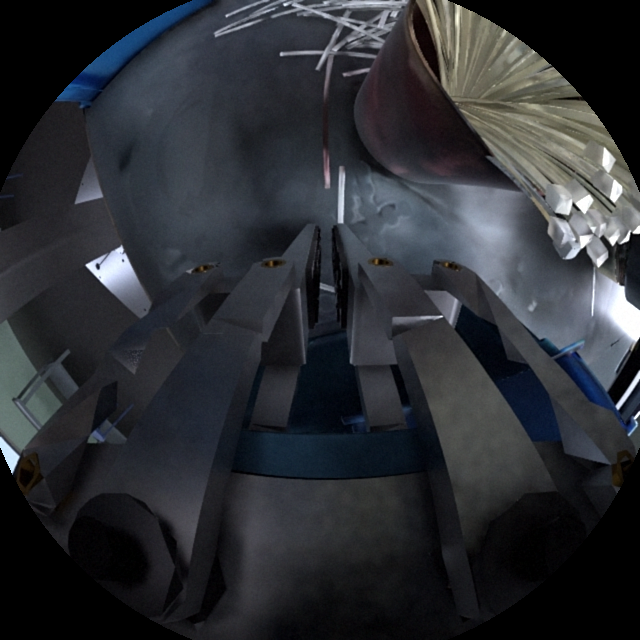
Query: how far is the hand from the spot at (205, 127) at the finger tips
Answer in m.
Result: The gap is 0.119 metres.
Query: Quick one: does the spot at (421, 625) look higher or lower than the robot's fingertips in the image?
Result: In the image, the spot at (421, 625) appears lower than the robot's fingertips.
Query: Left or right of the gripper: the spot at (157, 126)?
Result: Left, as far as I can tell.
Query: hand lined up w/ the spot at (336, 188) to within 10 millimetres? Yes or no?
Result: no
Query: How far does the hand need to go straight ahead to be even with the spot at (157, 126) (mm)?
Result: Still 28 millimetres.
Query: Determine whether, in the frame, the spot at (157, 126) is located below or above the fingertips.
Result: In the frame, the spot at (157, 126) is above the fingertips.
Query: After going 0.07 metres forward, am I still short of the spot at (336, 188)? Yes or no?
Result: no
